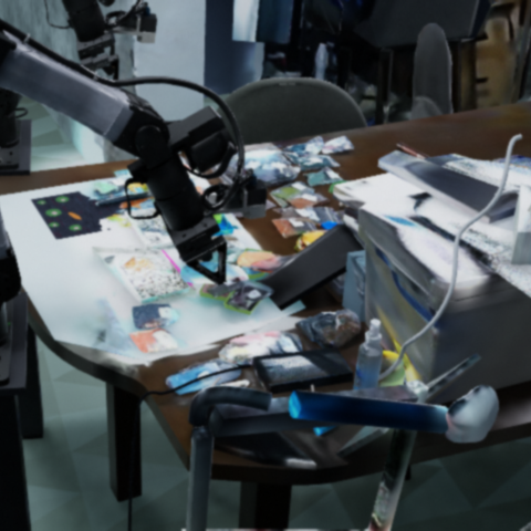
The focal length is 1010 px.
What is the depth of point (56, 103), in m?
1.220
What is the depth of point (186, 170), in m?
1.346
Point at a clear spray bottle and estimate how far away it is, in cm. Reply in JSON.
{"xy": [373, 358], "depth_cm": 126.7}
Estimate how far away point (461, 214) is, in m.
1.313
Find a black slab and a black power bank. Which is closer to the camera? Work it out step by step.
Black slab: at (290, 277), depth ≈ 151.7 cm
Black power bank: at (292, 370), depth ≈ 134.6 cm
Comparison: 134.6 < 151.7
Closer to the camera: black power bank
